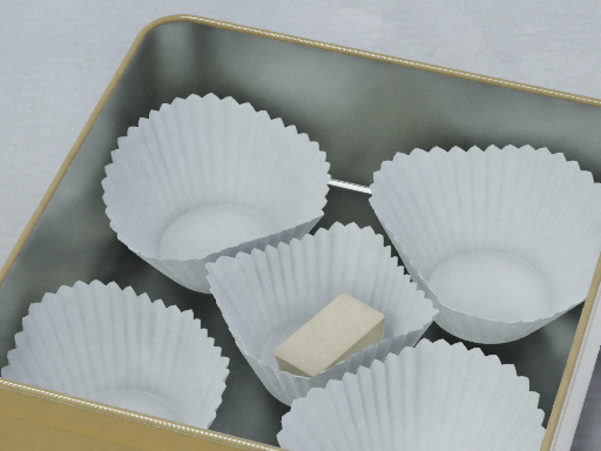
Operator: The white paper cup @ (198, 214) is how far from the camera?
Robot: The depth is 74.1 centimeters.
Operator: What distance separates the spot at (556, 161) from the camera?
Robot: I'd say 71.0 centimeters.
Operator: dist the spot at (378, 362) to the white paper cup @ (198, 214)?
Robot: Just about 12.1 centimeters.
Operator: How much distance separates the camera from the spot at (378, 362)?
Robot: Looks like 64.6 centimeters.
Operator: How far from the camera would you say the spot at (478, 161) is?
Robot: Maybe 71.8 centimeters.
